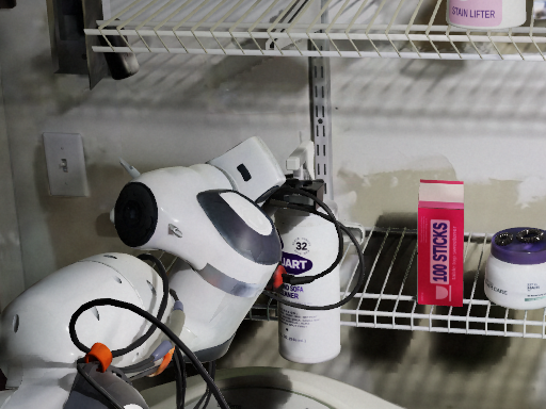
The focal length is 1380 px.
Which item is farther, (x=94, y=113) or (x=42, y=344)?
(x=94, y=113)

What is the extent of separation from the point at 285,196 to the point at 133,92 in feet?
2.132

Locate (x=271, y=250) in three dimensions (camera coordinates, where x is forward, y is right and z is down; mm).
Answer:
(1438, -2, 48)

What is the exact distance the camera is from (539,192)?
211.7 cm

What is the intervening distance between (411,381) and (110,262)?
1.148 meters

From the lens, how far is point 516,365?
2238mm

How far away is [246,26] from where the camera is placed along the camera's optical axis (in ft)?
6.020

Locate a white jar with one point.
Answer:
(512,280)

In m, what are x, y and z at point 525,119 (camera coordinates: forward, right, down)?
(2.079, 0.380, -0.128)

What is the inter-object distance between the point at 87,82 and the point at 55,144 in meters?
0.123

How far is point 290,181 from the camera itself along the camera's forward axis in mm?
1654

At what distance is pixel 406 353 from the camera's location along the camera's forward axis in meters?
2.274

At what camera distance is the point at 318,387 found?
6.630 feet

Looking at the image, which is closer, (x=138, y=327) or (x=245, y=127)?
(x=138, y=327)

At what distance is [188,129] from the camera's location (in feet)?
7.243

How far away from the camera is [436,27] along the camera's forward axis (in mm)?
1774

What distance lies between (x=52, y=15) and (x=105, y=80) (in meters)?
0.134

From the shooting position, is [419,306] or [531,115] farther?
[419,306]
